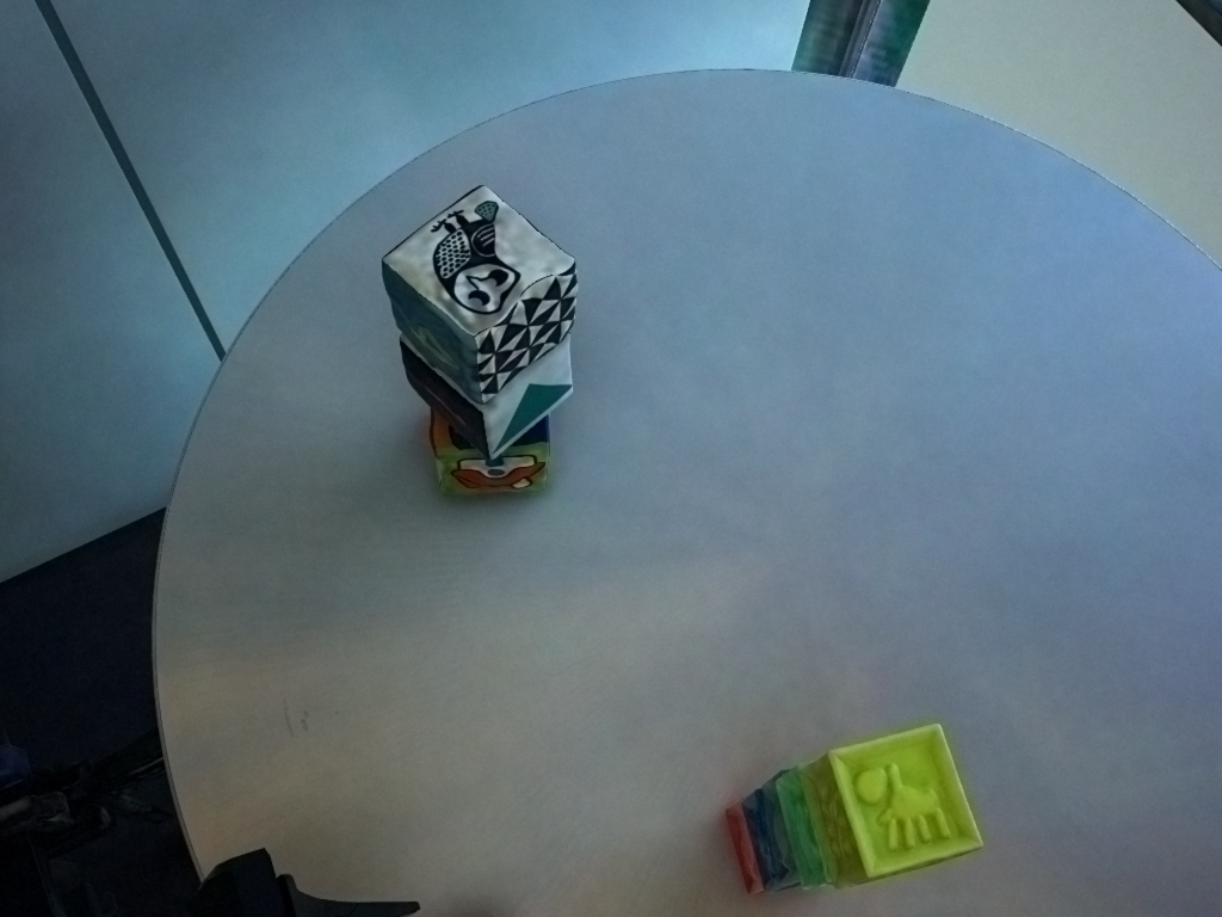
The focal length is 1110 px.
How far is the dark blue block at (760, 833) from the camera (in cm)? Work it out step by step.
True size ≈ 6.0 cm
Opposite edges: (746, 796), (782, 889)
Size in pixels = √((782 − 746)² + (889 − 796)²) = 100 px
Depth = focal length × true size ÷ size in pixels = 1110 × 6.0 ÷ 100 = 66.6 cm
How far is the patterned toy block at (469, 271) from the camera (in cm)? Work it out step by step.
True size ≈ 10.3 cm
Opposite edges: (428, 221), (539, 358)
Size in pixels = √((539 − 428)² + (358 − 221)²) = 176 px
Depth = focal length × true size ÷ size in pixels = 1110 × 10.3 ÷ 176 = 65.0 cm
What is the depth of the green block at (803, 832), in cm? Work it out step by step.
True size ≈ 5.7 cm
Opposite edges: (793, 768), (813, 888)
Size in pixels = √((813 − 793)² + (888 − 768)²) = 122 px
Depth = focal length × true size ÷ size in pixels = 1110 × 5.7 ÷ 122 = 51.9 cm
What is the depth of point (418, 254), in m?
0.613
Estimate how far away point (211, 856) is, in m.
0.699
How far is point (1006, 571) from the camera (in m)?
0.815
